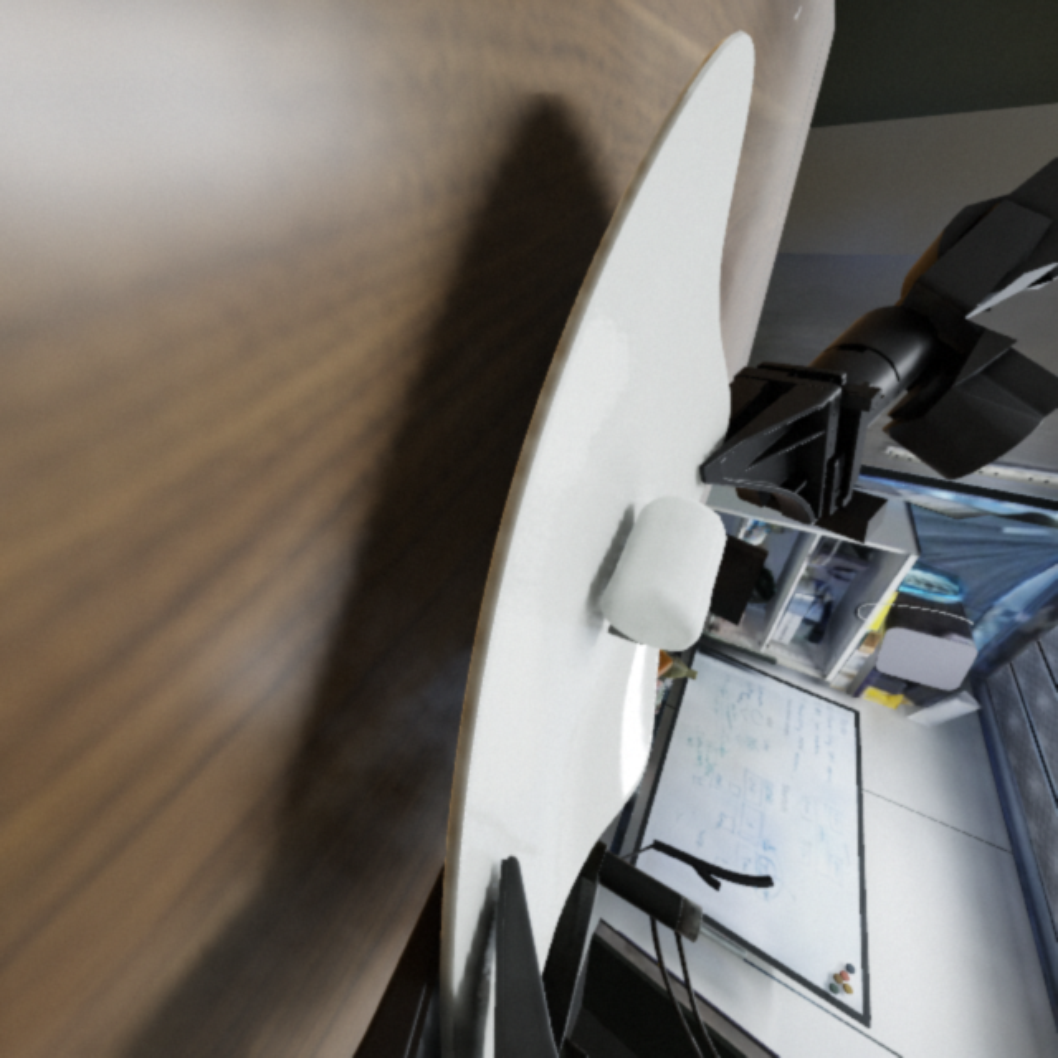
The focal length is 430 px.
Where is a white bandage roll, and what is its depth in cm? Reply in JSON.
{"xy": [675, 602], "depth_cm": 12.7}
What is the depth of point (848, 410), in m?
0.250
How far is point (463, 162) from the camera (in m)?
0.065
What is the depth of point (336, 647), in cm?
6.9
